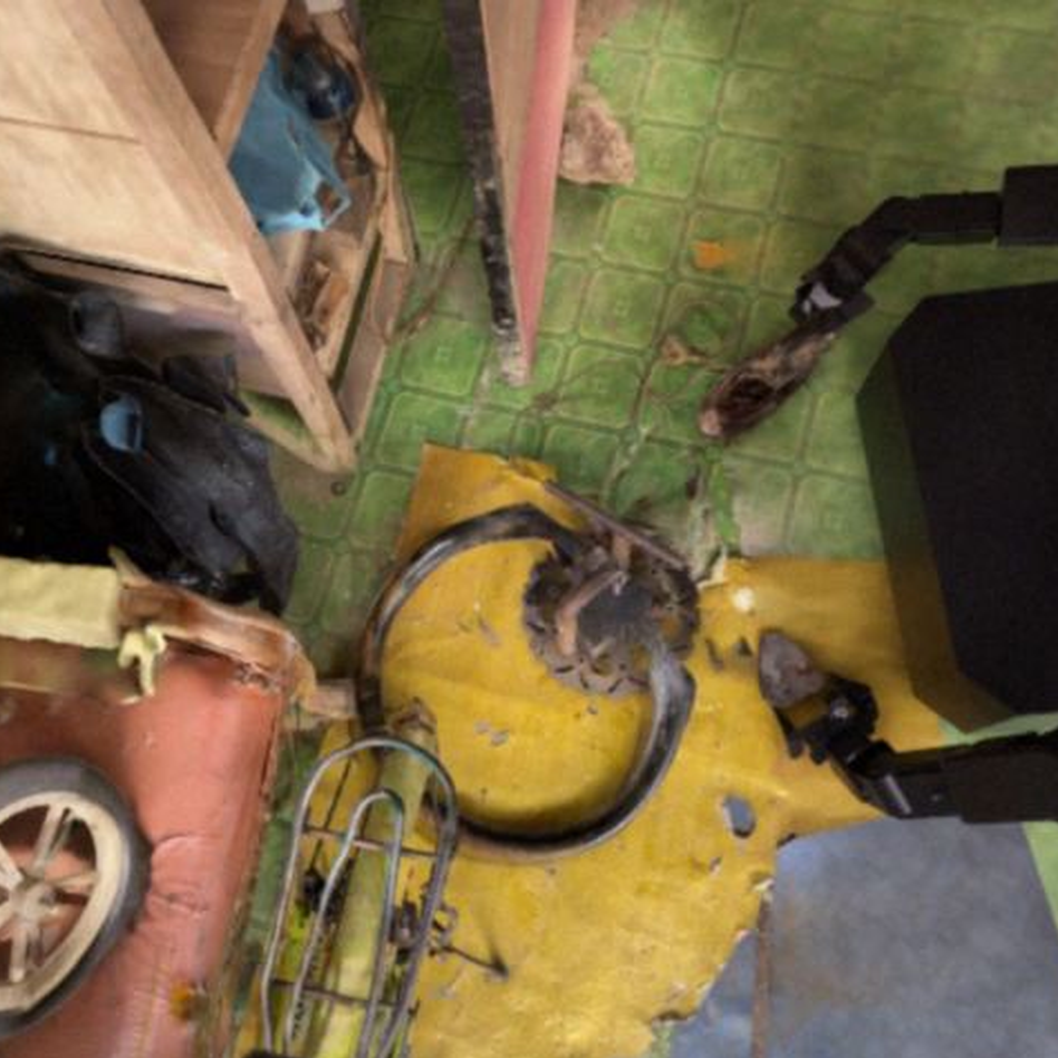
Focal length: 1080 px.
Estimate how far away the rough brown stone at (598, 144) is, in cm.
204.8
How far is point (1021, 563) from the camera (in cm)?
143.2
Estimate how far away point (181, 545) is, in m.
1.330
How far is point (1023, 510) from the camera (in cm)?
145.2
